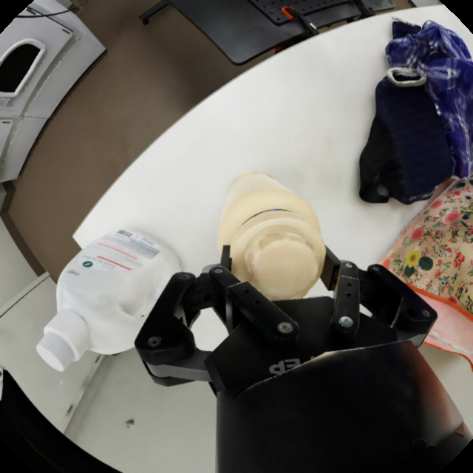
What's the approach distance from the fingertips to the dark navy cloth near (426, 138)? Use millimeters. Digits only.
125

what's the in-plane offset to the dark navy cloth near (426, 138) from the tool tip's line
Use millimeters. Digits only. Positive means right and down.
+301, -145

